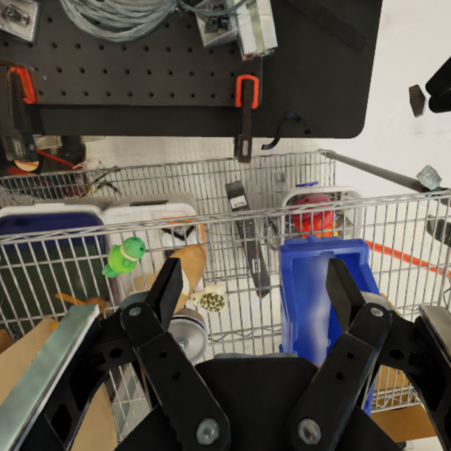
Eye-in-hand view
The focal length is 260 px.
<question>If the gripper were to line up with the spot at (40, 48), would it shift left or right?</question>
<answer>Left</answer>
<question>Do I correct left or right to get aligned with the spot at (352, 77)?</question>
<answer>Right</answer>
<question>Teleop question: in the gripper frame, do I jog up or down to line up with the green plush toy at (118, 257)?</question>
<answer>Down</answer>
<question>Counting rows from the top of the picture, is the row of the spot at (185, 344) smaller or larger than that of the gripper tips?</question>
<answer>Larger</answer>
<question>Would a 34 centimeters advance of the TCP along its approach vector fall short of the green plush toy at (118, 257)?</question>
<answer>No</answer>
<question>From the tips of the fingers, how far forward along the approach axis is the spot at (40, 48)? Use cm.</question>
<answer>Approximately 20.0 centimeters</answer>
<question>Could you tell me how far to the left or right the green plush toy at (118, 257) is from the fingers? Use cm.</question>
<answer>20.8 centimeters to the left</answer>
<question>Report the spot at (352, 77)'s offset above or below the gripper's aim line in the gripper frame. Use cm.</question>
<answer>12.0 centimeters up</answer>
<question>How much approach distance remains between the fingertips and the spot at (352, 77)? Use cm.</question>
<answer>Approximately 25.5 centimeters</answer>
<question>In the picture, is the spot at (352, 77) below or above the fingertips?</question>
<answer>Above</answer>
